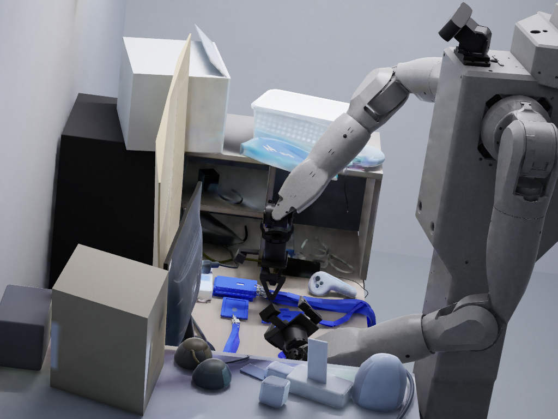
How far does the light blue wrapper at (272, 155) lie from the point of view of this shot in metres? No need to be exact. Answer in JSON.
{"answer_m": 4.5}
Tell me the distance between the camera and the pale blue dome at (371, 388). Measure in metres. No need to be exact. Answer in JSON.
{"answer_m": 3.3}
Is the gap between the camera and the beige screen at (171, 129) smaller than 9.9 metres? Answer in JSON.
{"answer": true}
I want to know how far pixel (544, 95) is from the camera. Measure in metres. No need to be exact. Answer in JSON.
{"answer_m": 3.7}
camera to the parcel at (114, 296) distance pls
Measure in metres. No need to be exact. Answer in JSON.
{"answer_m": 3.1}
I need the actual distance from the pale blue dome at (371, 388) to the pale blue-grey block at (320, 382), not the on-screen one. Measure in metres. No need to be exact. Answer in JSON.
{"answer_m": 0.1}
